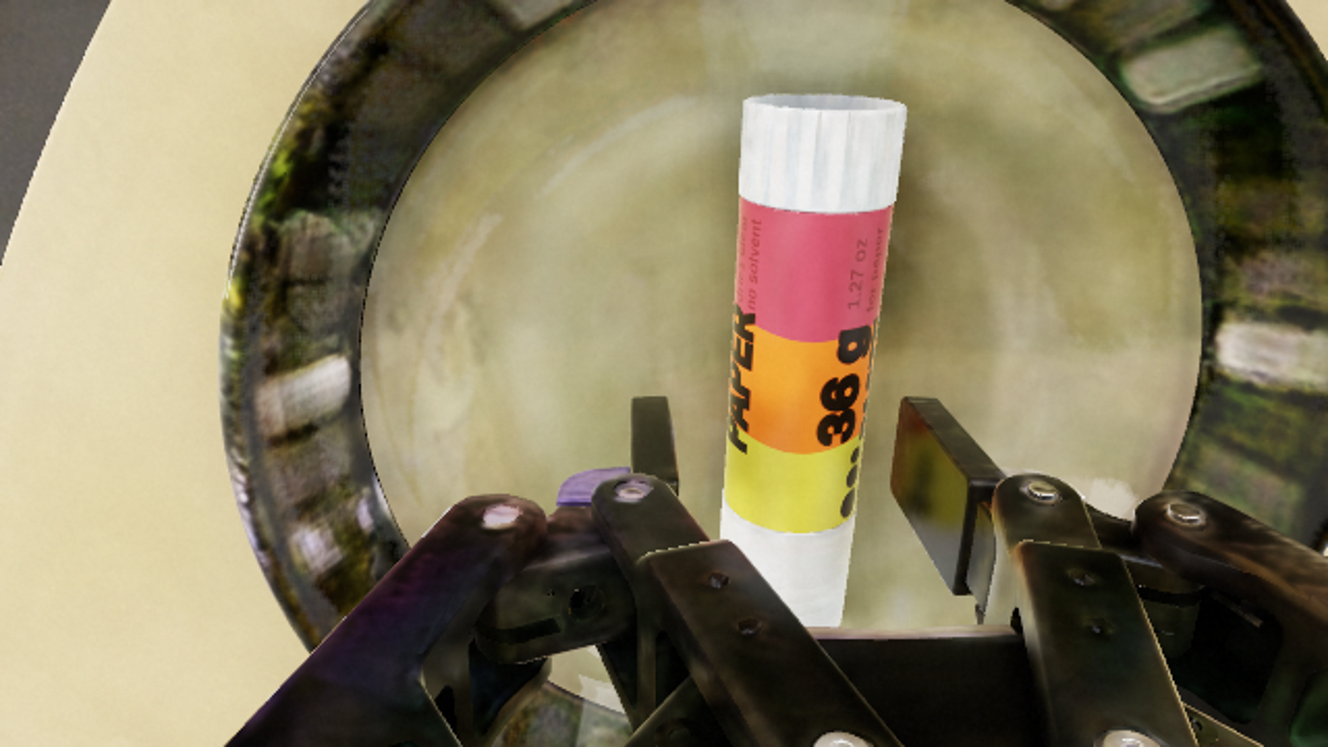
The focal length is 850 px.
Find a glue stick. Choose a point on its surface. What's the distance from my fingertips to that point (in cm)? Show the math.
Where the fingertips would meet: at (778, 435), depth ≈ 17.2 cm
Glue stick: at (799, 328), depth ≈ 15.6 cm
Ahead = object depth − fingertip depth = 15.6 − 17.2 = -1.6 cm
Right of the fingertips ≈ 0.2 cm
Down from the fingertips ≈ -2.1 cm
Straight-line distance = √(ahead² + right² + down²) = √((-1.6)² + 0.2² + (-2.1)²) = 2.6 cm
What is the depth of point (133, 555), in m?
0.219
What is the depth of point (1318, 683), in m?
0.103
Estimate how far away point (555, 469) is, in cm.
20.0
